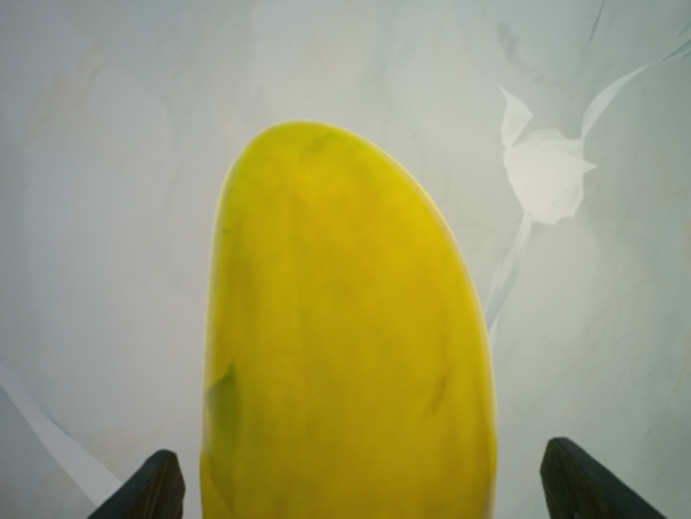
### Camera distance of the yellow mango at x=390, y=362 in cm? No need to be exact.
About 6 centimetres

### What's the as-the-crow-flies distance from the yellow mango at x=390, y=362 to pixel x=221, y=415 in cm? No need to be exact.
About 3 centimetres

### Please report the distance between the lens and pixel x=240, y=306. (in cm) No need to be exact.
About 6 centimetres

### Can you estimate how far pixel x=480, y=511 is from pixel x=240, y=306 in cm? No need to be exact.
About 5 centimetres

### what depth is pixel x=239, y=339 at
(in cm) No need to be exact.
About 6 centimetres

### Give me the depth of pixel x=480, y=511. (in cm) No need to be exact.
About 7 centimetres

